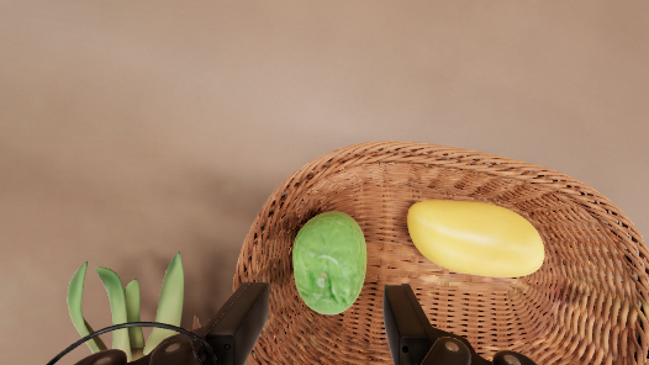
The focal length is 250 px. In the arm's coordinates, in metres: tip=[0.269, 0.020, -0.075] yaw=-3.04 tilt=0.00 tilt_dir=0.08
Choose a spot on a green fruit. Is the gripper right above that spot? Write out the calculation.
Green fruit: pixel (322, 264)
Going straight down, the gripper lands at: (330, 275)
Gap right in the image ≈ -0.006 m
Gap up in the image ≈ 0.008 m
Image right, in the arm's axes = (cos(yaw), sin(yaw)) = (cos(-3.04), sin(-3.04)) = (-0.995, -0.101)
Image up, in the arm's axes = (-sin(yaw), cos(yaw)) = (0.101, -0.995)
Move = gap right × image right + gap up × image up = -0.006 × (-0.995, -0.101) + 0.008 × (0.101, -0.995) = (0.007, -0.007) m
Goal = tip + move = (0.269, 0.020) + (0.007, -0.007) = (0.276, 0.013) m
Distance to move = √(0.007² + (-0.007)²) = 0.010 m
Lined up (within 0.02 m)? 0.010 < 0.02, so yes
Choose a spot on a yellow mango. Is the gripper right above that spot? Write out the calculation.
Yellow mango: pixel (506, 239)
Going straight down, the gripper lands at: (330, 275)
Gap right in the image ≈ 0.141 m
Gap up in the image ≈ 0.022 m
Image right, in the arm's axes = (cos(yaw), sin(yaw)) = (cos(-3.04), sin(-3.04)) = (-0.995, -0.101)
Image up, in the arm's axes = (-sin(yaw), cos(yaw)) = (0.101, -0.995)
Move = gap right × image right + gap up × image up = 0.141 × (-0.995, -0.101) + 0.022 × (0.101, -0.995) = (-0.138, -0.036) m
Goal = tip + move = (0.269, 0.020) + (-0.138, -0.036) = (0.131, -0.016) m
Distance to move = √((-0.138)² + (-0.036)²) = 0.143 m
Lined up (within 0.02 m)? 0.143 ≥ 0.02, so no
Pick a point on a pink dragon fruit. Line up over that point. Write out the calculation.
Pink dragon fruit: pixel (122, 307)
Going straight down, the gripper lands at: (330, 275)
Gap right in the image ≈ -0.157 m
Gap up in the image ≈ -0.029 m
Image right, in the arm's axes = (cos(yaw), sin(yaw)) = (cos(-3.04), sin(-3.04)) = (-0.995, -0.101)
Image up, in the arm's axes = (-sin(yaw), cos(yaw)) = (0.101, -0.995)
Move = gap right × image right + gap up × image up = -0.157 × (-0.995, -0.101) + (-0.029) × (0.101, -0.995) = (0.153, 0.045) m
Goal = tip + move = (0.269, 0.020) + (0.153, 0.045) = (0.422, 0.065) m
Distance to move = √(0.153² + 0.045²) = 0.159 m
Lined up before the move (within 0.02 m)? 0.159 ≥ 0.02, so no
